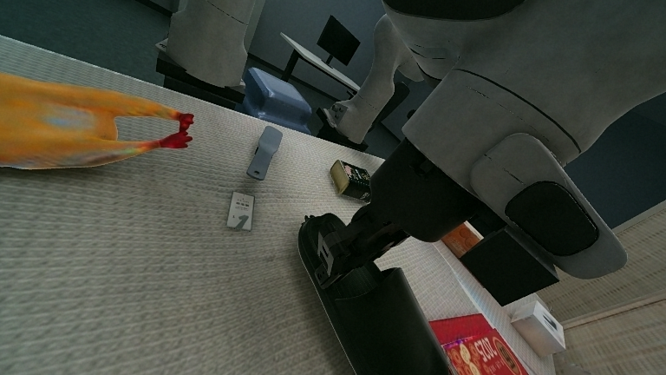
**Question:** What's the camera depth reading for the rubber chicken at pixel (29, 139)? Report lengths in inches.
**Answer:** 6.4 inches.

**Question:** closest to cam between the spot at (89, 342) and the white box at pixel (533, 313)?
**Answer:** The spot at (89, 342).

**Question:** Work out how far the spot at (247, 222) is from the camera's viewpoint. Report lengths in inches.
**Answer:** 10.9 inches.

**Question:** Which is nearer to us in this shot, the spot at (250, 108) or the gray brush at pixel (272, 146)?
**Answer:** The gray brush at pixel (272, 146).

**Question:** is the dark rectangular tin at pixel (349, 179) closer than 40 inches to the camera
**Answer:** Yes.

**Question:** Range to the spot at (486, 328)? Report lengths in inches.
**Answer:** 16.0 inches.

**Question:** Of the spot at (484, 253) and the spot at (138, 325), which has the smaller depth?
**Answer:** The spot at (484, 253).

